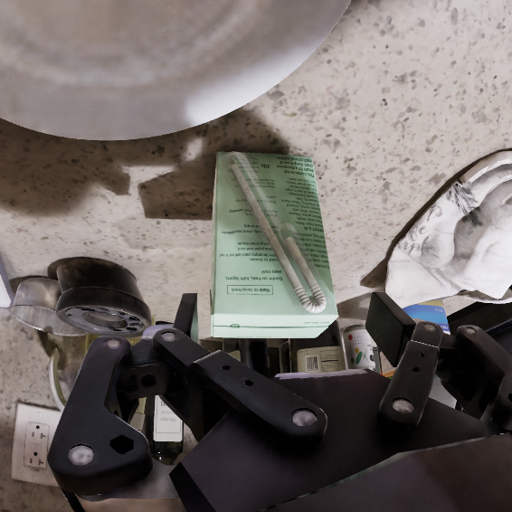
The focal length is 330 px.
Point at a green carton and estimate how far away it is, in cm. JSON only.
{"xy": [274, 249], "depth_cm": 16.5}
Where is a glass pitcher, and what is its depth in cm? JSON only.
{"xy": [59, 401], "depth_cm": 34.8}
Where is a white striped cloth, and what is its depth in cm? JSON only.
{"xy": [427, 260], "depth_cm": 28.7}
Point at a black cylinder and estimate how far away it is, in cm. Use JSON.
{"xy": [94, 293], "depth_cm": 28.1}
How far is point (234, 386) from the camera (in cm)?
7.9
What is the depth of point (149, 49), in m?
0.14
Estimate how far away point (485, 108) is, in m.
0.16
